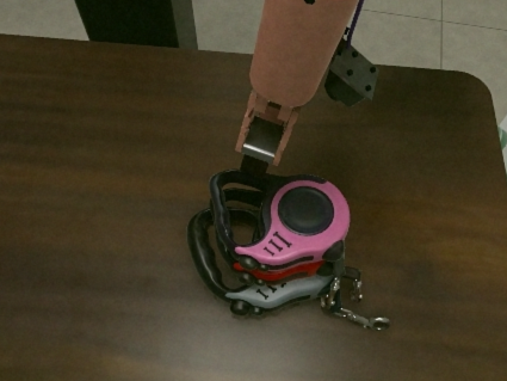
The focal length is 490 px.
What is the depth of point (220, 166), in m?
0.545
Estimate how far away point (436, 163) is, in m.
0.557
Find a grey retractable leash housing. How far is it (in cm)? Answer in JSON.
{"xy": [289, 293], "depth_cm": 44.1}
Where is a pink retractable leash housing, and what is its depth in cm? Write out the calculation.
Position in the image: (285, 216)
Endpoints: (218, 233), (344, 244)
Size in the image = sqrt((344 - 218)**2 + (244 - 233)**2) = 126 px
Real size ~ 10.6 cm
Depth = focal length * real size / size in the image = 490 * 10.6 / 126 = 41.2 cm
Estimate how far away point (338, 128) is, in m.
0.577
